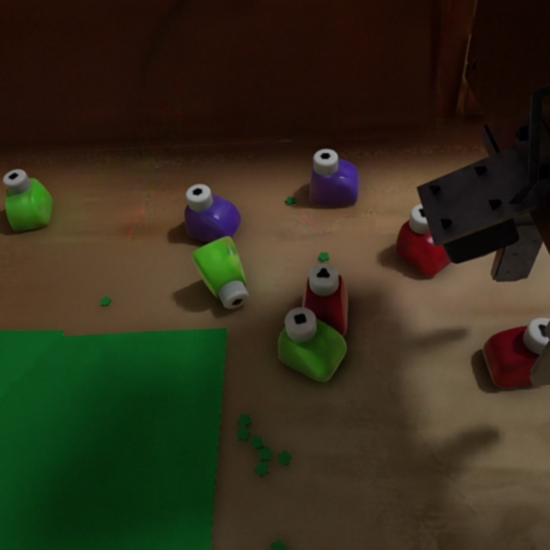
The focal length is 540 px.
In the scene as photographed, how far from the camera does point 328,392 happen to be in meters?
0.277

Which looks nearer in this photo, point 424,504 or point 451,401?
point 424,504

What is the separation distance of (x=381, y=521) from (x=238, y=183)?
0.766 ft

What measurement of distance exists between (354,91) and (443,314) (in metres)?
0.179

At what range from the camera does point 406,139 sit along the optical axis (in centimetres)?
38.7

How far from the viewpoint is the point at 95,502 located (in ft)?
0.836

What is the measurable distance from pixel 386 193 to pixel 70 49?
25.5 centimetres

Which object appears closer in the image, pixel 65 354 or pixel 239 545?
pixel 239 545

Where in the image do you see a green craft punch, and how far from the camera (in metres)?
[320, 361], 0.269 metres

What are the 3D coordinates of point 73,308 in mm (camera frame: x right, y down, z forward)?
(-122, 20, 328)

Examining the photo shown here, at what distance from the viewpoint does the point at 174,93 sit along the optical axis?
1.312 feet

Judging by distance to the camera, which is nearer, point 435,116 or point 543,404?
point 543,404

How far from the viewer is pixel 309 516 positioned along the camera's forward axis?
24.2 cm

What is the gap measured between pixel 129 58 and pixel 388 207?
8.64 inches

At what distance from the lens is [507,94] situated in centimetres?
18.8

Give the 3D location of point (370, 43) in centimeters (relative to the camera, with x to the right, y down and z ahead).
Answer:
(6.6, -16.1, 37.7)

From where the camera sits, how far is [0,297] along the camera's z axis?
339 millimetres

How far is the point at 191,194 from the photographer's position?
331 mm

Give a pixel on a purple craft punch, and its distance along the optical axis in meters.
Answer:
[217, 216], 0.334 meters
